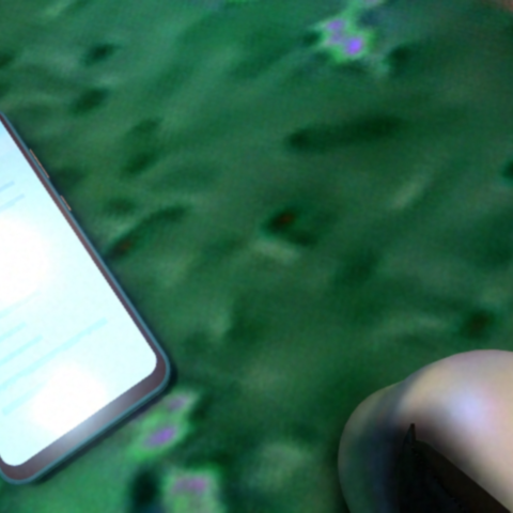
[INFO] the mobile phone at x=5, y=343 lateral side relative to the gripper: left
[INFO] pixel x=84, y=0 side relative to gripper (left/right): left
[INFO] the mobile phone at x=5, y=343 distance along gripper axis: 9.0 cm
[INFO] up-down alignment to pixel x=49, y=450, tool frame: 6.8 cm down
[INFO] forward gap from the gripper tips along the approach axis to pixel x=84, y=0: 25.1 cm
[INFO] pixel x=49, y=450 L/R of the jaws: left
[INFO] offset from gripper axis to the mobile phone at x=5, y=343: 7.6 cm to the left / 4.1 cm down
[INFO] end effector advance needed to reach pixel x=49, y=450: 5.8 cm
